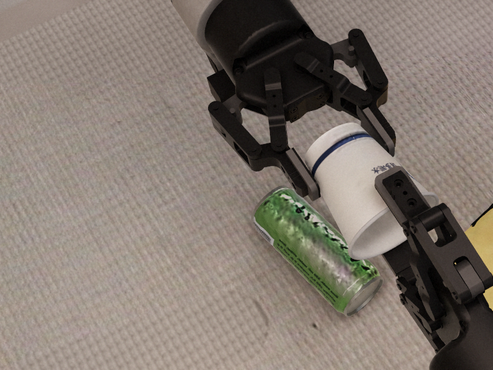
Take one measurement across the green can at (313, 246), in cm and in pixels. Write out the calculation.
Actual span ≈ 14.7 cm
Endpoints: (264, 197), (368, 301)
Apparent span = √((368 - 264)² + (301 - 197)²) = 147 px
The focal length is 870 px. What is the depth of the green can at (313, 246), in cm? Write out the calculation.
Depth = focal length · actual span / apparent span = 870 · 14.7 / 147 = 87.0 cm
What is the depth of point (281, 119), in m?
0.642
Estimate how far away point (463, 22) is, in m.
1.014
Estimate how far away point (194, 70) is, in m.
1.010
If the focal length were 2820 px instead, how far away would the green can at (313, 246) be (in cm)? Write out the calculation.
Depth = focal length · actual span / apparent span = 2820 · 14.7 / 147 = 282.0 cm
